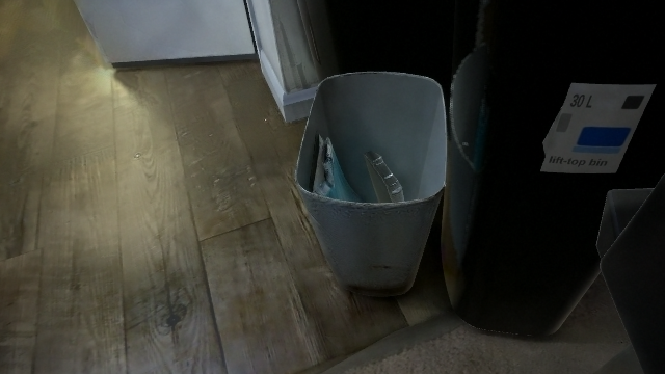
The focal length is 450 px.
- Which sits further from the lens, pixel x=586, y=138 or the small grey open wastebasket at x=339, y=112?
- the small grey open wastebasket at x=339, y=112
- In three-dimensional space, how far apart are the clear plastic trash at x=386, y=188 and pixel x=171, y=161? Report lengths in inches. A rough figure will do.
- about 22 inches
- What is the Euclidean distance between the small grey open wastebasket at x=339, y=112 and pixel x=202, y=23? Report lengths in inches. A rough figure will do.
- about 26 inches
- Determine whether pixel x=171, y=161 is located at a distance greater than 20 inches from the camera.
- yes
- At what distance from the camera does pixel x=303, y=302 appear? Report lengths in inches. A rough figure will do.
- about 32 inches
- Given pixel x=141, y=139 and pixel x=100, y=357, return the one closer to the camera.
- pixel x=100, y=357
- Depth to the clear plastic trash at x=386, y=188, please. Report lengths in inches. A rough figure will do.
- about 33 inches
